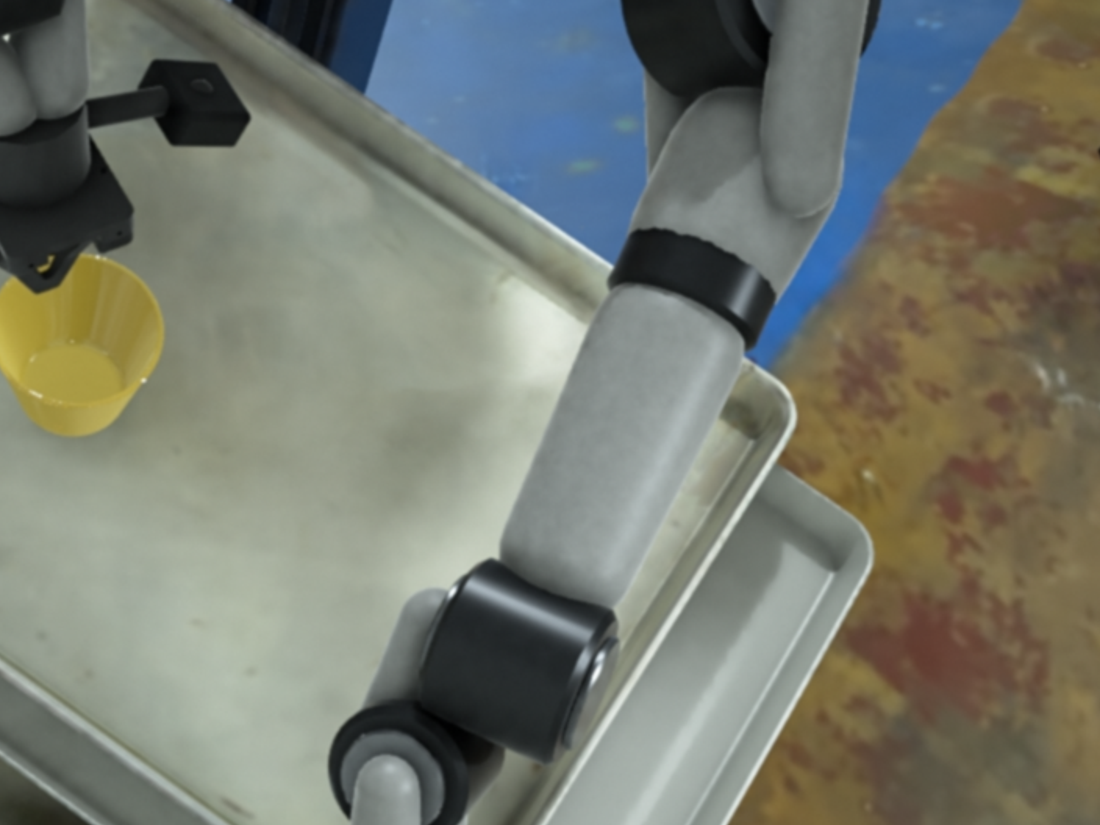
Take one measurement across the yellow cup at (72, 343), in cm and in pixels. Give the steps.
True span ≈ 8.9 cm
Opposite edges: (7, 381), (154, 297)
Apparent span = sqrt((154 - 7)^2 + (381 - 297)^2) = 169 px
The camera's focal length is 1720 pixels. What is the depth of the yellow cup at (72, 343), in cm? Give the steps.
Depth = focal length * true span / apparent span = 1720 * 8.9 / 169 = 90.6 cm
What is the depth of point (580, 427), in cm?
64.9
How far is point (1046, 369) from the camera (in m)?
2.07
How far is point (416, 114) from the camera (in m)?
2.05
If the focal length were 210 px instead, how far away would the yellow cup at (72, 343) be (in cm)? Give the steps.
Depth = focal length * true span / apparent span = 210 * 8.9 / 169 = 11.1 cm
